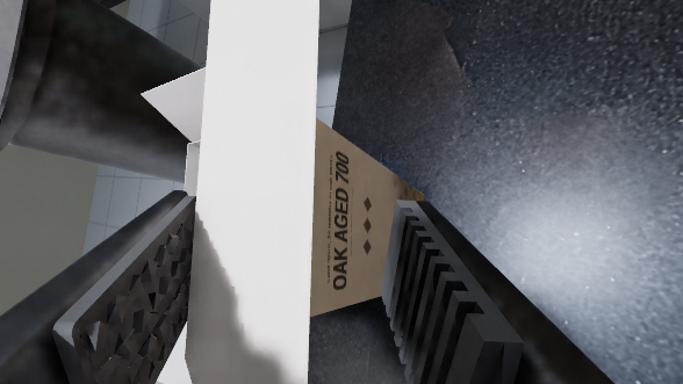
Compute the depth of the gift box at (294, 202) in camera coordinates.
It's 6 cm away.
Need depth of point (175, 98) from the camera.
Around 16 cm.
Say the depth of point (251, 158).
It's roughly 6 cm from the lens.
What distance is point (294, 35) from the camera at?
Estimated at 7 cm.
